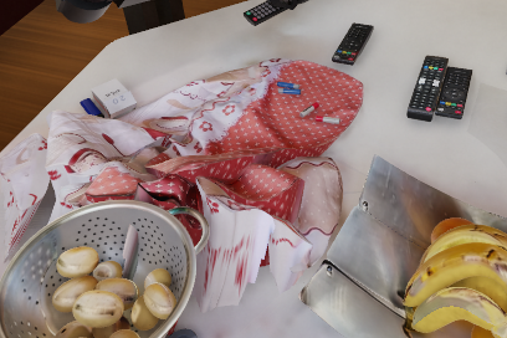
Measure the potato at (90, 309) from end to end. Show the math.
Physical span ≈ 6.0 cm
Edge pixels: (72, 309), (123, 309)
Span in pixels = 123 - 72 = 51 px
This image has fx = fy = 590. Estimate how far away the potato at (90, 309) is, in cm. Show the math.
Distance = focal length · physical span / span in pixels = 590 · 6.0 / 51 = 69.4 cm
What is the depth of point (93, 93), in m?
1.166
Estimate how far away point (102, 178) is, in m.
0.800
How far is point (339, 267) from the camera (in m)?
0.757
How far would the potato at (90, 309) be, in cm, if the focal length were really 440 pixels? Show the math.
Distance = focal length · physical span / span in pixels = 440 · 6.0 / 51 = 51.8 cm
